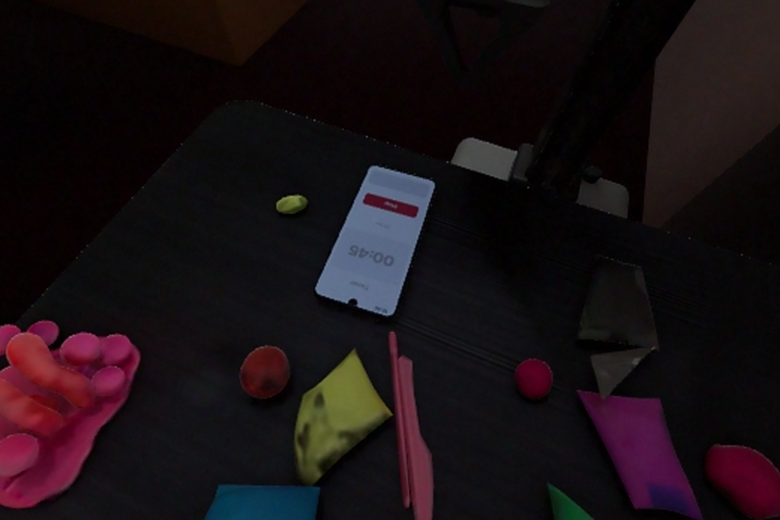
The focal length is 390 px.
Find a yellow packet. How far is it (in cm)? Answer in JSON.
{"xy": [323, 419], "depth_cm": 24.9}
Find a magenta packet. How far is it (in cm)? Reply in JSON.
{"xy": [640, 474], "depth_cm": 23.6}
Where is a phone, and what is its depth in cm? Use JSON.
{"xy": [369, 253], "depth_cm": 32.6}
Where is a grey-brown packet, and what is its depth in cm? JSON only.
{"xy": [616, 284], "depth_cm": 30.5}
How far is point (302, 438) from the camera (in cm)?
24.5
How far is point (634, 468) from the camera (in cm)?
23.8
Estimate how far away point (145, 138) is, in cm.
132.1
